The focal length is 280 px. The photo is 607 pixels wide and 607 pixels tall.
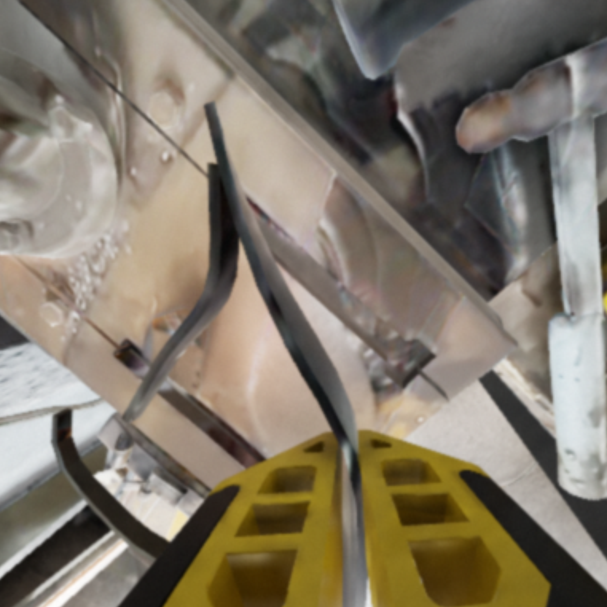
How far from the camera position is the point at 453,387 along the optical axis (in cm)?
11.7

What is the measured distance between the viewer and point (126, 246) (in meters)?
0.151

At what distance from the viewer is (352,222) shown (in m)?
0.117

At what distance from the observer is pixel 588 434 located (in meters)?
0.128

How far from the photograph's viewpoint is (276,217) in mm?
127

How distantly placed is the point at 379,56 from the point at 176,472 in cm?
47.4

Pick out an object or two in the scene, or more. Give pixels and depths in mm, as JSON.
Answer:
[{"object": "dark thin curved strip", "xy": [271, 282], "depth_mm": 70}, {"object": "grey hammer", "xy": [563, 85], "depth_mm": 98}]

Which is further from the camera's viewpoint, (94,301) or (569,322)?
(94,301)

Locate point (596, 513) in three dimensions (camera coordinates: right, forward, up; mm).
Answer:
(342, 257, -245)

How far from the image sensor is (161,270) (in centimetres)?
14.8

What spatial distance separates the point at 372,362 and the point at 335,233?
0.060 metres

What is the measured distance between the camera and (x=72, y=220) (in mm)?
143

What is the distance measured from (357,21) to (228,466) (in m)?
0.198

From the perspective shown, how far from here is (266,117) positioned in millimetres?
121

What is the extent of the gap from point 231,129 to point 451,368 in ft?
0.456

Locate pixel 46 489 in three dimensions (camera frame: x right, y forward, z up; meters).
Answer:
(-0.955, 1.178, -0.726)

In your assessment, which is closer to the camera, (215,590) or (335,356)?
(215,590)

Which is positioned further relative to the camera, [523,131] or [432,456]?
[523,131]
